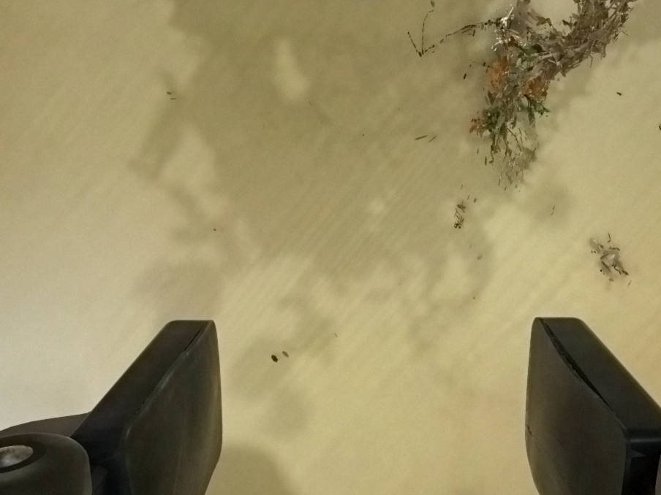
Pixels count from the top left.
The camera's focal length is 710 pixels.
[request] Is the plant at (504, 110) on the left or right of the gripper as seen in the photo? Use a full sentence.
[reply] To line up with the plant at (504, 110), the gripper must shift right.
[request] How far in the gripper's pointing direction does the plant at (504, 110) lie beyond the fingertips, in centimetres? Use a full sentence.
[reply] The approach-axis offset between the TCP and the plant at (504, 110) is 23.2 centimetres.
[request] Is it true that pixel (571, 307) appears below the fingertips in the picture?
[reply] No.
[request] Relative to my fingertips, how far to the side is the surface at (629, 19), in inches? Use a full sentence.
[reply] To be in line with the surface at (629, 19), the fingertips should slide 5.6 inches to the right.
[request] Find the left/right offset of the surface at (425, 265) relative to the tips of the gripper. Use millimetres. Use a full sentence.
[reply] Taken left-right from the claw, the surface at (425, 265) is located 29 millimetres to the right.
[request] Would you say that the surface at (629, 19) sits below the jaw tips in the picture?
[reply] No.
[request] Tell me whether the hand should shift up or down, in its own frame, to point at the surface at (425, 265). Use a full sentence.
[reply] To aim directly at the surface at (425, 265), the end effector must shift, in its own frame, down.
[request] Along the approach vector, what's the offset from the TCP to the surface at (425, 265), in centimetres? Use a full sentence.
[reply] The forward distance from the fingertips along the gripper's axis to the surface at (425, 265) is 29.2 centimetres.
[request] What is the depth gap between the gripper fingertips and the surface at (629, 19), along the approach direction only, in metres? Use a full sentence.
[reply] The gripper's remaining advance to be level with the surface at (629, 19) is 0.321 metres.
